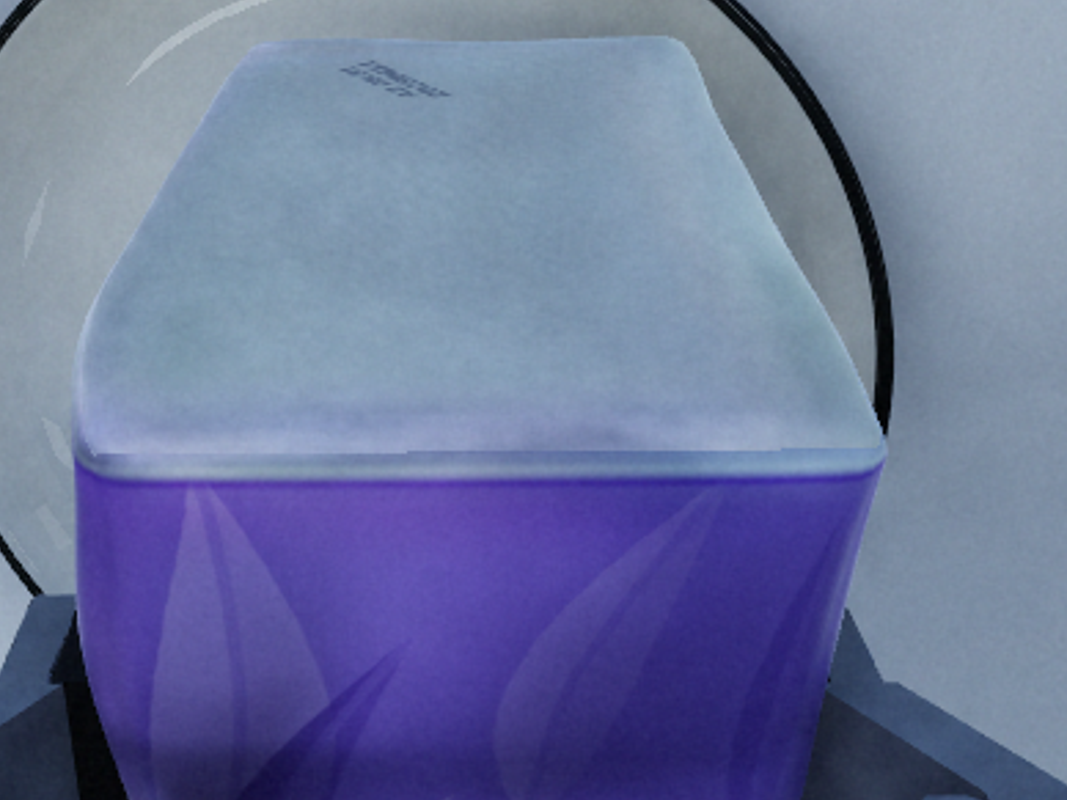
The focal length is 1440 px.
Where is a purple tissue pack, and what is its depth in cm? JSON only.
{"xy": [452, 353], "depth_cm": 11.3}
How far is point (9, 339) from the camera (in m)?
0.294
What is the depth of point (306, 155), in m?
0.147
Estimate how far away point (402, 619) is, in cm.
11.0
